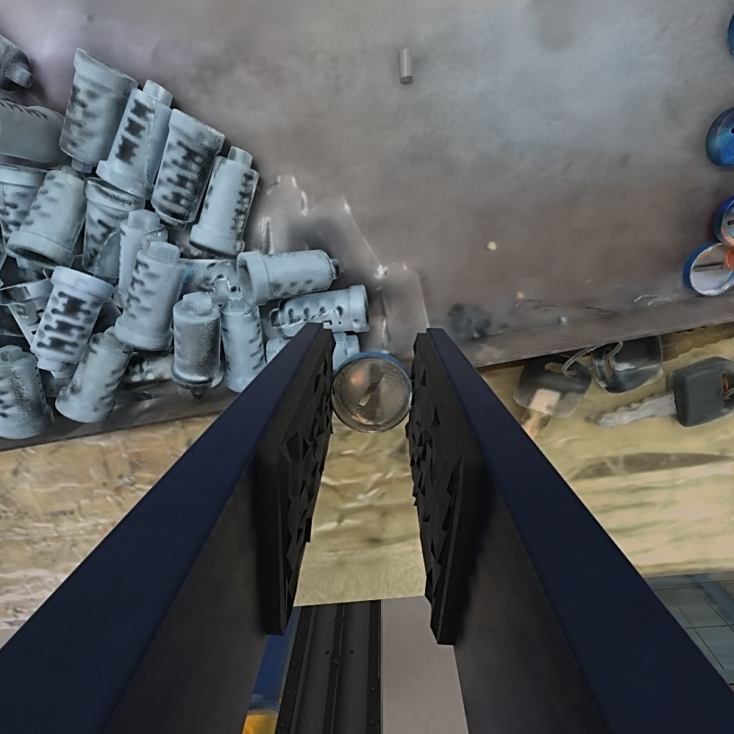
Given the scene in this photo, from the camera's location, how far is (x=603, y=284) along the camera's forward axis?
0.149 m

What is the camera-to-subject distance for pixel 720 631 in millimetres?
1193

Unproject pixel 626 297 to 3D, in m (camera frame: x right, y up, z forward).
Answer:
(0.095, 0.025, 0.150)

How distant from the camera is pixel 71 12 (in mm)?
127

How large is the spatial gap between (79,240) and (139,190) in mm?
39

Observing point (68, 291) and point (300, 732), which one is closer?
point (68, 291)

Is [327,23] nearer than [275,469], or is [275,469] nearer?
[275,469]

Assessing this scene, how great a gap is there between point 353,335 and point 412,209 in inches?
1.93

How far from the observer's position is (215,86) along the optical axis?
0.132 metres

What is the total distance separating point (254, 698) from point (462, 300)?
4.509 ft

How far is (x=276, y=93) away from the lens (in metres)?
0.132

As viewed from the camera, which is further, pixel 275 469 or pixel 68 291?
pixel 68 291

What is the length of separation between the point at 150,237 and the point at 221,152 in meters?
0.038

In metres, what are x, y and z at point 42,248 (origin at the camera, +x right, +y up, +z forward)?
(-0.100, 0.036, 0.125)

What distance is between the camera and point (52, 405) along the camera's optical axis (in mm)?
172

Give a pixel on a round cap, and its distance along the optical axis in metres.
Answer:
(354, 379), 0.089 metres

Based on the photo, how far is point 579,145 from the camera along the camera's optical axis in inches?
5.29

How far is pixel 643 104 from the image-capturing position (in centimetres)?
13.0
